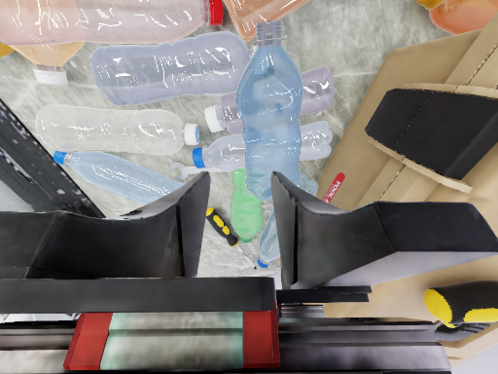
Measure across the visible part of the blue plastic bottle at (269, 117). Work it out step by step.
Real size ~ 20.6 cm
Edges: (269, 20), (269, 200)
Size in the image = 200 - 20 = 180 px
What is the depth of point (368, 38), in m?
0.262
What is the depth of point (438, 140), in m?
0.140
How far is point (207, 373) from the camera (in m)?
0.031
